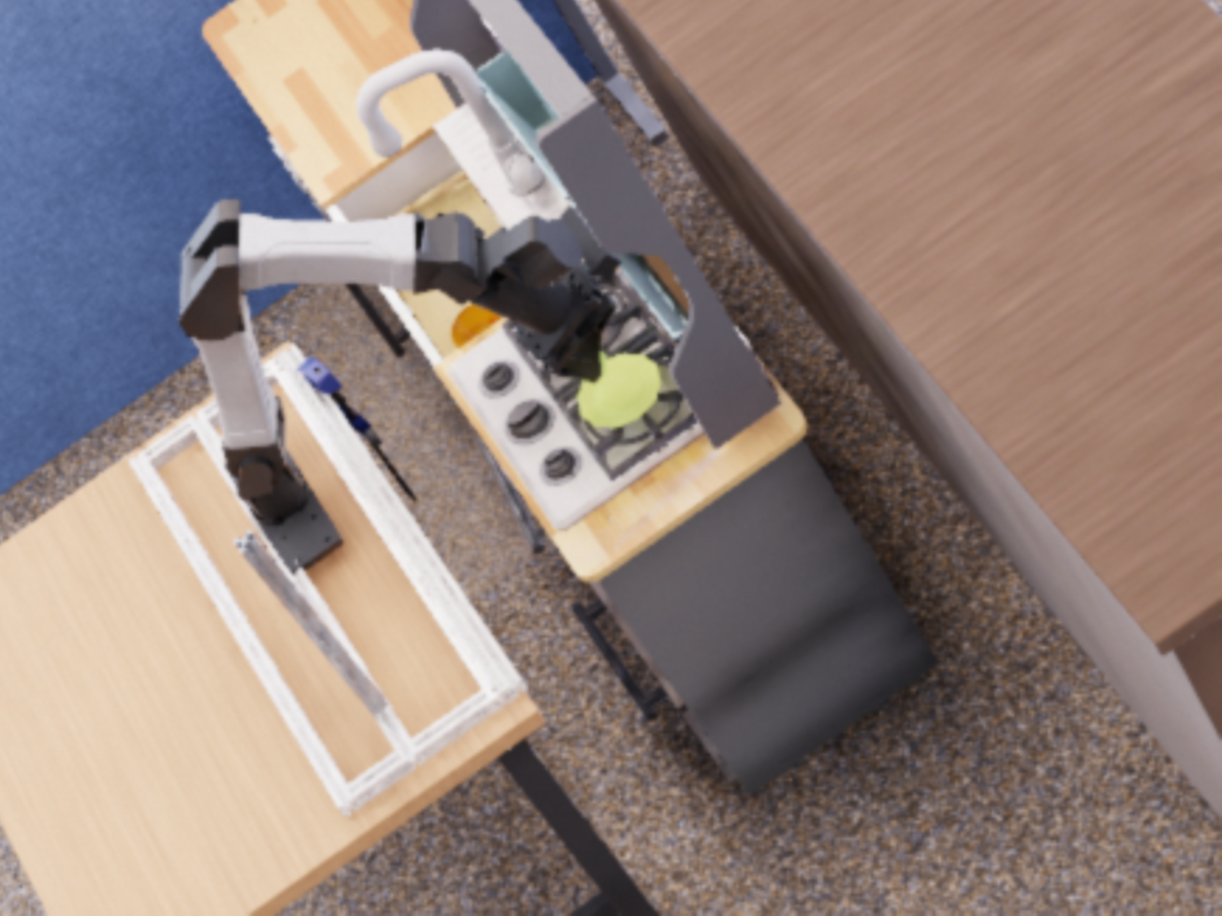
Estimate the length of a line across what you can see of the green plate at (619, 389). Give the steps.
Actual span ≈ 9.5 cm
Edge pixels: (587, 421), (652, 362)
Span in the image = √((652 - 587)² + (421 - 362)²) = 88 px
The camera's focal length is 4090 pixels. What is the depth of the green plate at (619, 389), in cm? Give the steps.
Depth = focal length × actual span / span in the image = 4090 × 9.5 / 88 = 441.5 cm
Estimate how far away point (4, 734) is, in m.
4.53
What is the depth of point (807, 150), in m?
4.32
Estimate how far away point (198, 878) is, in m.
4.30
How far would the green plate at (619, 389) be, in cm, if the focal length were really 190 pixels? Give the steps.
Depth = focal length × actual span / span in the image = 190 × 9.5 / 88 = 20.5 cm
